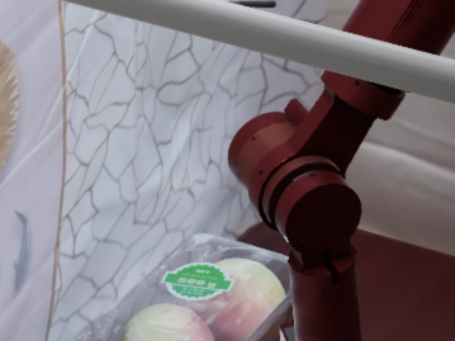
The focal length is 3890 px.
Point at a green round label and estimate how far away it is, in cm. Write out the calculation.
Location: (209, 280)
Edge pixels: (168, 291), (226, 271)
Size in the image = √((226 − 168)² + (291 − 271)²) = 61 px
Physical size ≈ 5.1 cm
Depth = focal length × physical size ÷ size in the image = 3890 × 5.1 ÷ 61 = 325.2 cm
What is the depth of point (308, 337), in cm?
270.8
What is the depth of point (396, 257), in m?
3.260
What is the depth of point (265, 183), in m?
2.671
